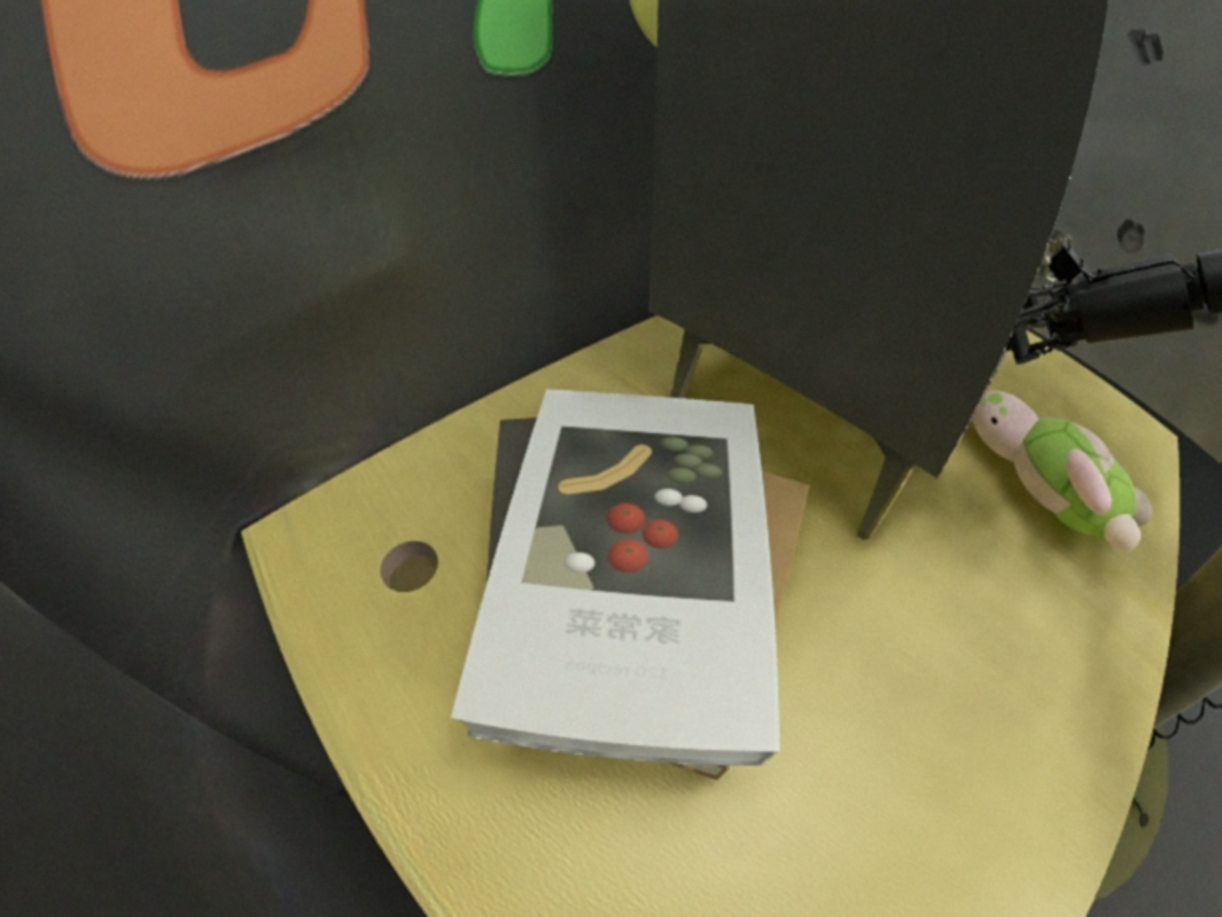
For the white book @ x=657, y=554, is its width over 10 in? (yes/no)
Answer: no
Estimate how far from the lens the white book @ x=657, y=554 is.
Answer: 12.5 in
